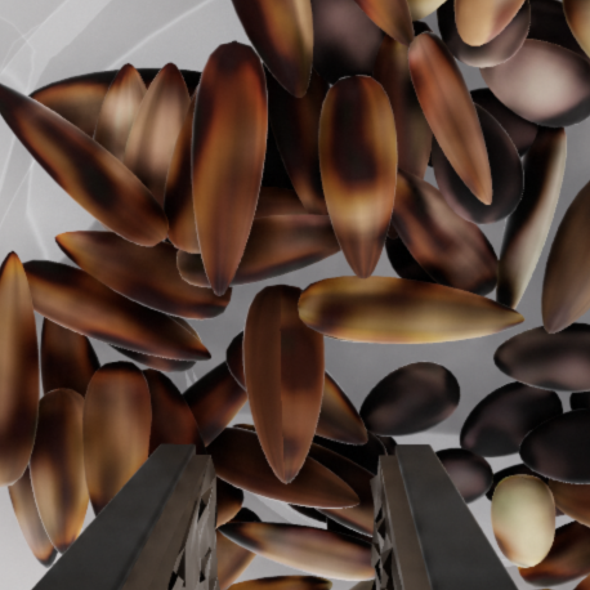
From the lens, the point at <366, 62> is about 9.0 centimetres away.
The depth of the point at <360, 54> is 8.9 centimetres.
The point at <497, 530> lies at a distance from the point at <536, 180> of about 5.2 centimetres.
